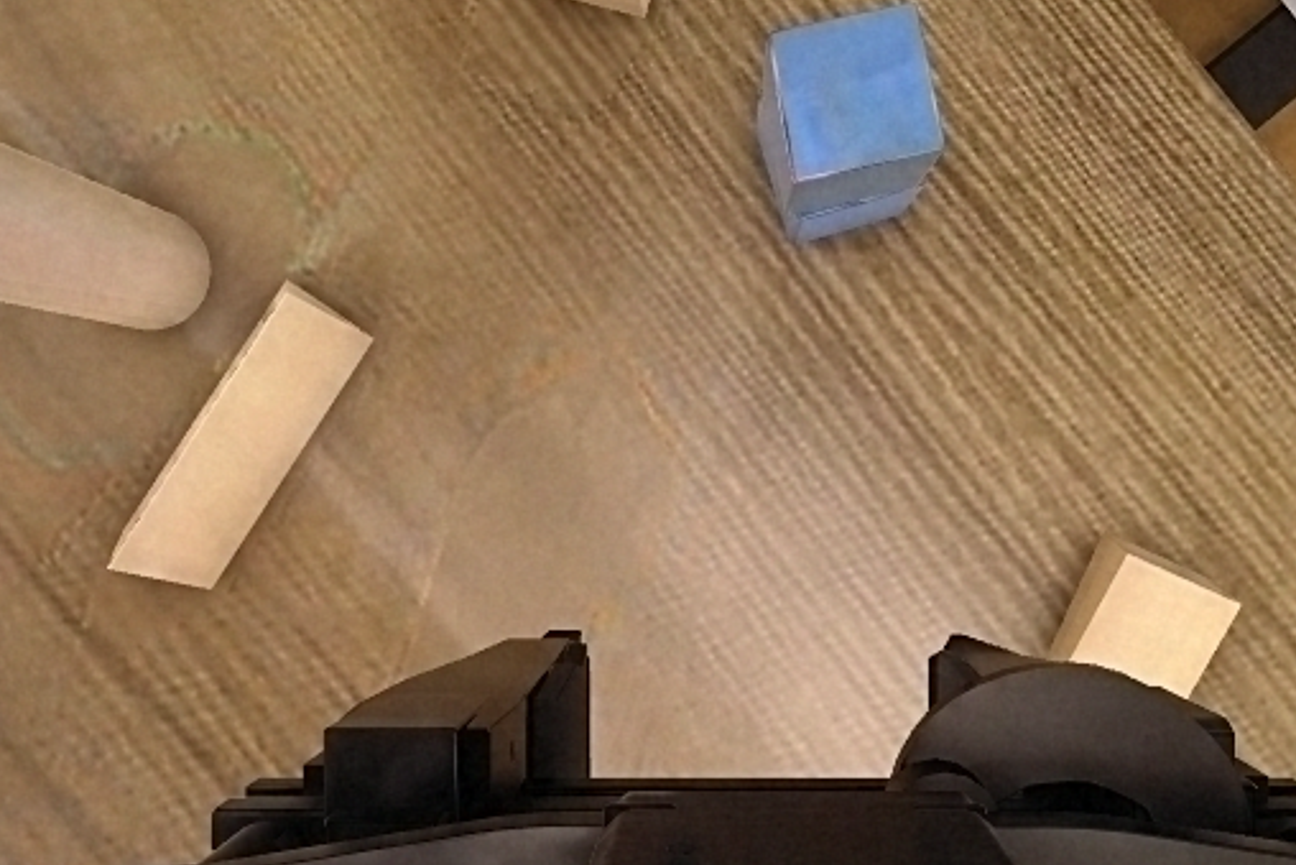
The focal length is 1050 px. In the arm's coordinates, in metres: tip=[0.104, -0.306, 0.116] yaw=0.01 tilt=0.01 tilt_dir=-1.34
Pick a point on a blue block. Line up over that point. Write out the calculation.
Blue block: pixel (832, 144)
Spot straight below the gripper: (744, 592)
Gap right in the picture ≈ 0.016 m
Gap up in the picture ≈ 0.094 m
Picture right, in the arm's axes = (cos(yaw), sin(yaw)) = (cos(0.01), sin(0.01)) = (1.000, 0.010)
Picture up, in the arm's axes = (-sin(yaw), cos(yaw)) = (-0.010, 1.000)
Move = gap right × picture right + gap up × picture up = 0.016 × (1.000, 0.010) + 0.094 × (-0.010, 1.000) = (0.015, 0.094) m
New position = tip + move = (0.104, -0.306) + (0.015, 0.094) = (0.119, -0.212) m
Length of the move = √(0.015² + 0.094²) = 0.095 m
Lined up before moving (within 0.02 m)? 0.095 ≥ 0.02, so no
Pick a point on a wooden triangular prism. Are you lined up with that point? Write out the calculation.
Wooden triangular prism: pixel (241, 429)
Spot straight below the gripper: (744, 592)
Gap right in the picture ≈ -0.117 m
Gap up in the picture ≈ 0.040 m
Picture right, in the arm's axes = (cos(yaw), sin(yaw)) = (cos(0.01), sin(0.01)) = (1.000, 0.010)
Picture up, in the arm's axes = (-sin(yaw), cos(yaw)) = (-0.010, 1.000)
Move = gap right × picture right + gap up × picture up = -0.117 × (1.000, 0.010) + 0.040 × (-0.010, 1.000) = (-0.117, 0.039) m
New position = tip + move = (0.104, -0.306) + (-0.117, 0.039) = (-0.013, -0.267) m
Length of the move = √((-0.117)² + 0.039²) = 0.123 m
Lined up (within 0.02 m)? 0.123 ≥ 0.02, so no
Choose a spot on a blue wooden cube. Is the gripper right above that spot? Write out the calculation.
Blue wooden cube: pixel (894, 202)
Spot straight below the gripper: (744, 592)
Gap right in the picture ≈ 0.034 m
Gap up in the picture ≈ 0.092 m
Picture right, in the arm's axes = (cos(yaw), sin(yaw)) = (cos(0.01), sin(0.01)) = (1.000, 0.010)
Picture up, in the arm's axes = (-sin(yaw), cos(yaw)) = (-0.010, 1.000)
Move = gap right × picture right + gap up × picture up = 0.034 × (1.000, 0.010) + 0.092 × (-0.010, 1.000) = (0.033, 0.092) m
New position = tip + move = (0.104, -0.306) + (0.033, 0.092) = (0.137, -0.214) m
Length of the move = √(0.033² + 0.092²) = 0.098 m
Lined up (within 0.02 m)? 0.098 ≥ 0.02, so no
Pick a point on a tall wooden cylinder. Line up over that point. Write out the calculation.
Tall wooden cylinder: pixel (72, 238)
Spot straight below the gripper: (744, 592)
Gap right in the picture ≈ -0.131 m
Gap up in the picture ≈ 0.077 m
Picture right, in the arm's axes = (cos(yaw), sin(yaw)) = (cos(0.01), sin(0.01)) = (1.000, 0.010)
Picture up, in the arm's axes = (-sin(yaw), cos(yaw)) = (-0.010, 1.000)
Move = gap right × picture right + gap up × picture up = -0.131 × (1.000, 0.010) + 0.077 × (-0.010, 1.000) = (-0.132, 0.076) m
New position = tip + move = (0.104, -0.306) + (-0.132, 0.076) = (-0.028, -0.230) m
Length of the move = √((-0.132)² + 0.076²) = 0.152 m
Lined up before moving (within 0.02 m)? 0.152 ≥ 0.02, so no
